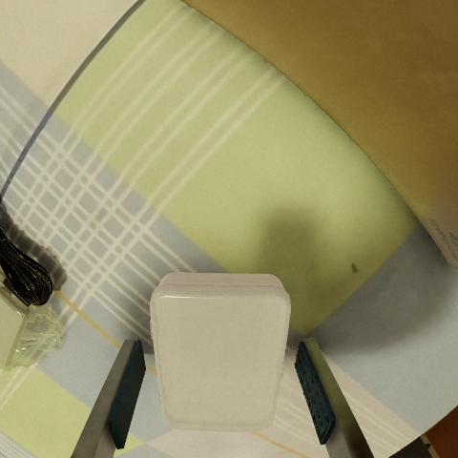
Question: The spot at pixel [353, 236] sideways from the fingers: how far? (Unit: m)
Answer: Maybe 0.064 m to the right.

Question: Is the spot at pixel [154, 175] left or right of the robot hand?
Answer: Pretty sure it's left.

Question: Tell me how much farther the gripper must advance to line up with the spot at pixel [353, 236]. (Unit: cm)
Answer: Still 0.8 cm.

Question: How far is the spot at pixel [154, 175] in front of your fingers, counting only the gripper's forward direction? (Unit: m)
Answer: Close to 0.013 m.

